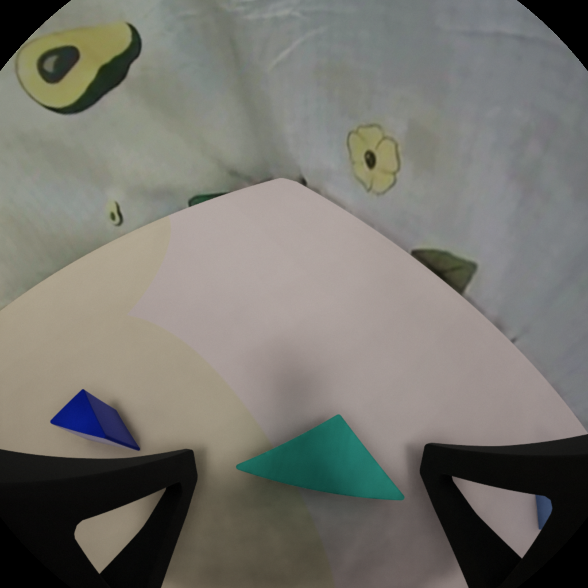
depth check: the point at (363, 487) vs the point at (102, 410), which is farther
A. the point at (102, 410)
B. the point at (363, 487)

A

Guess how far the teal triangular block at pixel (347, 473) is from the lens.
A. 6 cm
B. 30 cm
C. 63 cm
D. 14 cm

A

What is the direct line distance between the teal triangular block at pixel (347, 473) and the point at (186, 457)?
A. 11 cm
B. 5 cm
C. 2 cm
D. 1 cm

B

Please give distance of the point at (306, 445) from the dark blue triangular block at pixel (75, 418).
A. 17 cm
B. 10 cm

B

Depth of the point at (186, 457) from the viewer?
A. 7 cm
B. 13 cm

A

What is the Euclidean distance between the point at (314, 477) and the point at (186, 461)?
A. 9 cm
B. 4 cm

B

